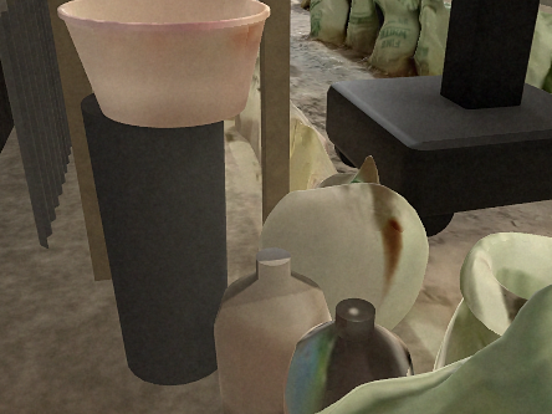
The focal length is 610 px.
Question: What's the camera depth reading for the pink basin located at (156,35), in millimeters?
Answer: 703

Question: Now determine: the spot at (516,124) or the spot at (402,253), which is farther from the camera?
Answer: spot at (516,124)

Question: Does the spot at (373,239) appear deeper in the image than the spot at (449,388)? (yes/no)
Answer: Yes

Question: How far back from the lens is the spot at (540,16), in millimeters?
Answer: 2104

